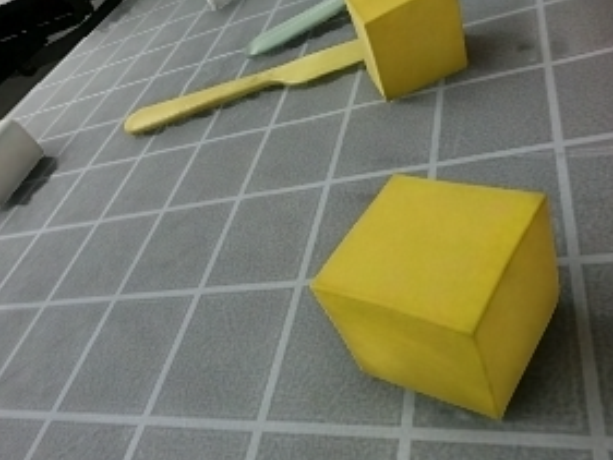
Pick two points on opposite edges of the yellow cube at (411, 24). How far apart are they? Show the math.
Real span ≈ 4.2 cm
Endpoints: (361, 47), (458, 4)
Span in the image = √((458 - 361)² + (47 - 4)²) = 106 px
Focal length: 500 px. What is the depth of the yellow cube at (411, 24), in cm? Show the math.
Distance = focal length × real span / span in the image = 500 × 4.2 / 106 = 19.8 cm
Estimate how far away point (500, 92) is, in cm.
18.2
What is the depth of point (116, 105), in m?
0.323
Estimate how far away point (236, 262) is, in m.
0.176
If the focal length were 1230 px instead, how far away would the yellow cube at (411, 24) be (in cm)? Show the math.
Distance = focal length × real span / span in the image = 1230 × 4.2 / 106 = 48.7 cm
